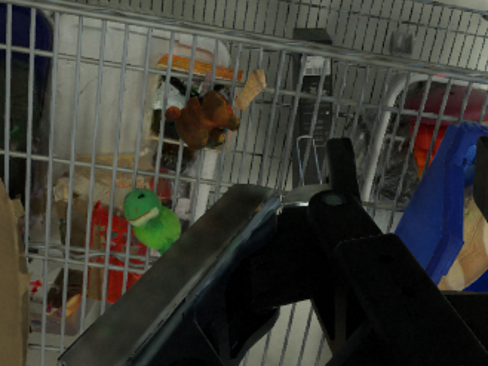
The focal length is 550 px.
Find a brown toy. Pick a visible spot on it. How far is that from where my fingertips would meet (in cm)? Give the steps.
Where the fingertips would meet: pixel (411, 164), depth ≈ 17.1 cm
Brown toy: pixel (220, 113), depth ≈ 48.9 cm
Forward = object depth - fingertip depth = 48.9 - 17.1 = 31.8 cm
Right of the fingertips ≈ -10.0 cm
Down from the fingertips ≈ -1.4 cm
Total distance = √(forward² + right² + down²) = √(31.8² + (-10.0)² + (-1.4)²) = 33.4 cm
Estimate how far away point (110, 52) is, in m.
0.92
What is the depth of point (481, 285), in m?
0.57
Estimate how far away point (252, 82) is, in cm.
50.5
